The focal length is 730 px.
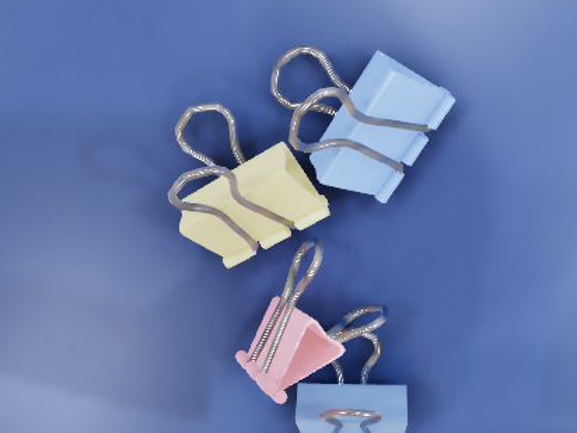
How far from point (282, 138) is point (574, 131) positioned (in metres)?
0.034

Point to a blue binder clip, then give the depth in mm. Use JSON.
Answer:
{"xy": [366, 412], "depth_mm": 85}

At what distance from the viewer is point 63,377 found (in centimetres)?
10.5

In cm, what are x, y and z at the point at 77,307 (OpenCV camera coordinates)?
(-2.9, 1.3, 9.9)

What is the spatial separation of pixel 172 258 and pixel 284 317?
0.018 metres

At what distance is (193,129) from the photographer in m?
0.086

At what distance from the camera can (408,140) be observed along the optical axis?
0.263 ft

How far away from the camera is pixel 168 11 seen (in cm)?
8.0

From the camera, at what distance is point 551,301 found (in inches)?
3.57

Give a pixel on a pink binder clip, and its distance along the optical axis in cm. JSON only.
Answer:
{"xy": [279, 358], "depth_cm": 8.2}

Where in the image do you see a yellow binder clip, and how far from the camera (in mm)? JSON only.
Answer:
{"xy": [210, 213], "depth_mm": 79}

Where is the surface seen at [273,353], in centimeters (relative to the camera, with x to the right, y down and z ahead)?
(-0.2, 1.6, 8.4)

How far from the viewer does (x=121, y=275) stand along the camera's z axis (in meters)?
0.096

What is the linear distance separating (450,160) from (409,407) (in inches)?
1.47

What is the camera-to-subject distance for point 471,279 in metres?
0.090

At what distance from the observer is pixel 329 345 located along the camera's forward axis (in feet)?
0.276

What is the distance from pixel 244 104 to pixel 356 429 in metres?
0.046
